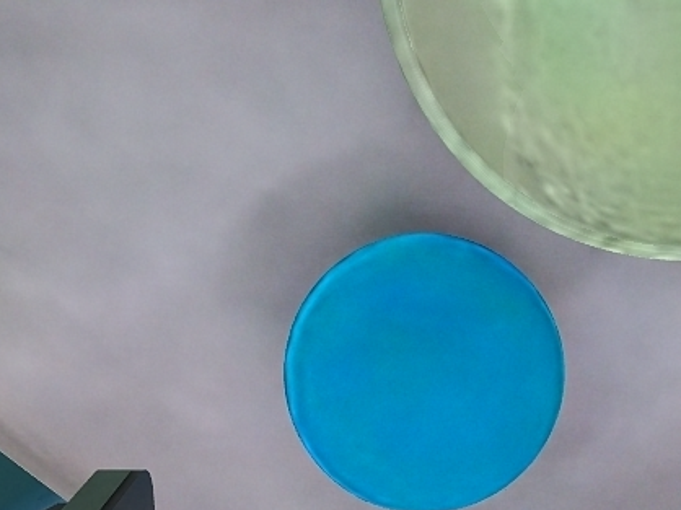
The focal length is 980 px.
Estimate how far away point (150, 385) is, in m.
0.270
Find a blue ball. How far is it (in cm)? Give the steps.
Location: (460, 393)
Edges: (283, 373), (565, 373)
Apparent span = 565 − 283 = 282 px
Real span ≈ 6.1 cm
Depth = focal length × real span / apparent span = 980 × 6.1 / 282 = 21.2 cm
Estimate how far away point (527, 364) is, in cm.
20.4
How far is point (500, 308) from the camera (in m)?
0.203
